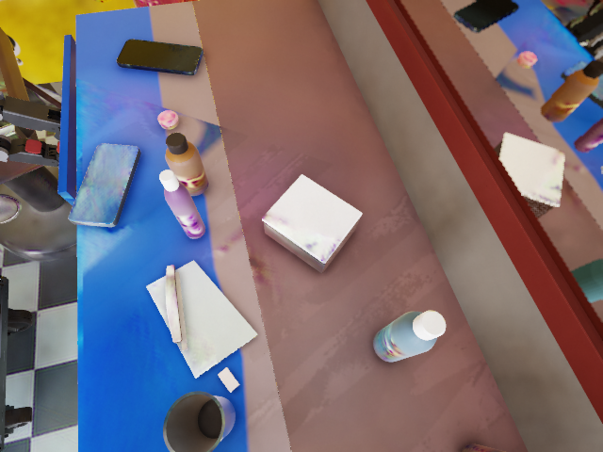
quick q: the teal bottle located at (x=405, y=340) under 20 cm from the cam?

no

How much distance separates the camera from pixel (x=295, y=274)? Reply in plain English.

I'd estimate 54.4 cm.

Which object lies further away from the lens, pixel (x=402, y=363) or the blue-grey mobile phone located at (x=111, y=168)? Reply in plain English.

The blue-grey mobile phone located at (x=111, y=168) is farther.

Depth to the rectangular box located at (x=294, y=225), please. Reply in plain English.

It's 51.9 cm away.

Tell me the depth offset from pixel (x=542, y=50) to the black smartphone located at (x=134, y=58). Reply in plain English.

About 40.6 cm further away.

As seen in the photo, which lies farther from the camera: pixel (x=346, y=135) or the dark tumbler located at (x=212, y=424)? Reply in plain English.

Pixel (x=346, y=135) is deeper.

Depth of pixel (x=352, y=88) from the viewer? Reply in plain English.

That's 72.5 cm.

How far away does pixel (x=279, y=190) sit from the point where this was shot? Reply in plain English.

Somewhere near 61.0 cm.

